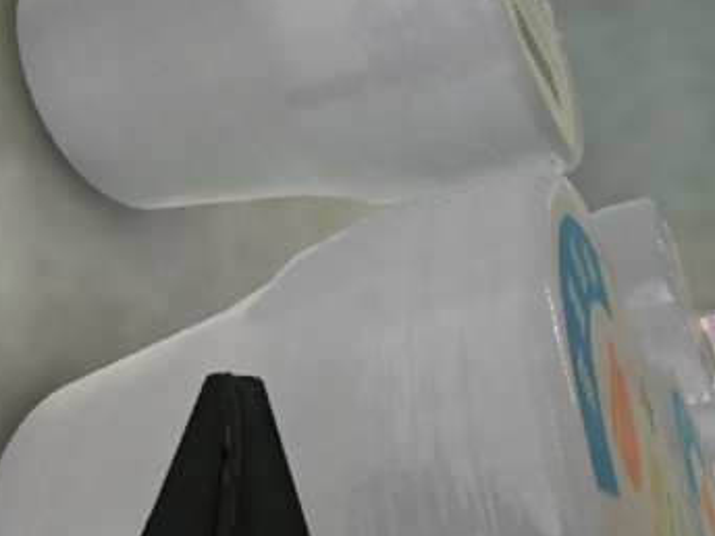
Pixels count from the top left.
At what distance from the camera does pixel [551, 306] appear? 13.6 cm
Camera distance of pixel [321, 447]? 13.9 cm
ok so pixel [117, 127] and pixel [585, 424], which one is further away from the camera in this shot Pixel [117, 127]
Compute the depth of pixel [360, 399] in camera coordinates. 13.8 cm
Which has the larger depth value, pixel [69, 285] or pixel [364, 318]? Pixel [69, 285]
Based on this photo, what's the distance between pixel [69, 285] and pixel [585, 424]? 15.5 cm
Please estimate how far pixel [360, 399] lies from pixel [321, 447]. 1.0 cm
